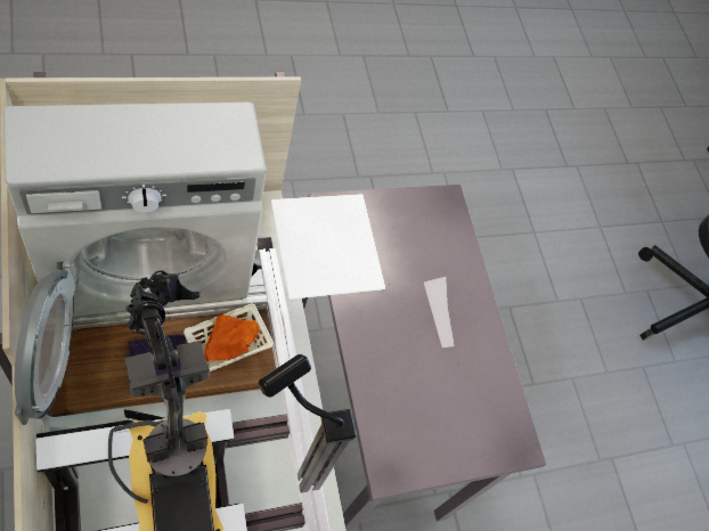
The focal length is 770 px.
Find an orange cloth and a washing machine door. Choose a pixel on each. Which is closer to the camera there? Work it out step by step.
Orange cloth: at (243, 334), depth ≈ 158.0 cm
Washing machine door: at (45, 344), depth ≈ 125.0 cm
Compare the depths: 125.0 < 158.0
Closer: washing machine door
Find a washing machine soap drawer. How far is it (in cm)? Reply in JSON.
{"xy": [79, 201], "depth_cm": 118.9}
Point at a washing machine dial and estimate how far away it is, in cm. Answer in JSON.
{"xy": [137, 196], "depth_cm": 120.5}
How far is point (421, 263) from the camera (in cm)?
196.8
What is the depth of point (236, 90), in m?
1.590
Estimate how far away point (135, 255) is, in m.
1.517
